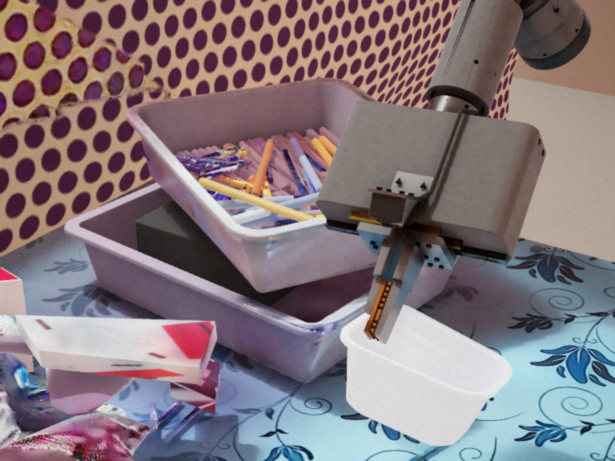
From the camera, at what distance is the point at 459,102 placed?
2.584 feet

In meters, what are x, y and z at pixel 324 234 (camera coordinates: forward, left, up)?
(0.954, -0.014, -0.003)

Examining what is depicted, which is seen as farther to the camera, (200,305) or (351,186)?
(200,305)

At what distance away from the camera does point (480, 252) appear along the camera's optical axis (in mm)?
757

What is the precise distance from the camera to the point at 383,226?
73.6 cm

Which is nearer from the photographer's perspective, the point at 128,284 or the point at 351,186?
the point at 351,186

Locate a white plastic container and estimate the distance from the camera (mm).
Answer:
(443, 397), 691 mm

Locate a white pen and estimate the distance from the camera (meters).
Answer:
[250, 214], 0.998 meters

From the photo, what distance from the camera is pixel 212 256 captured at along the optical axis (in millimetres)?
1061

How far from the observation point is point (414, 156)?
772 mm

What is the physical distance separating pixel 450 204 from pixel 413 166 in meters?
0.042

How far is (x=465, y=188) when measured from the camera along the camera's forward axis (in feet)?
2.451

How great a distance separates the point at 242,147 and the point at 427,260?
427 millimetres

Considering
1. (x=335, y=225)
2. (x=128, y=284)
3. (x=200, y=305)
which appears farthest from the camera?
(x=128, y=284)

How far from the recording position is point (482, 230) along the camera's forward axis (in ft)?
2.394

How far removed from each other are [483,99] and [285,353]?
299 millimetres

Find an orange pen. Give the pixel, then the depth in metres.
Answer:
(265, 162), 1.114 metres

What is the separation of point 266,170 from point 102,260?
180mm

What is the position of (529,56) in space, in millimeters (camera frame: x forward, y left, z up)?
(890, -174, 136)

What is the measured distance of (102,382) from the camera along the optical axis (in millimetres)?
841
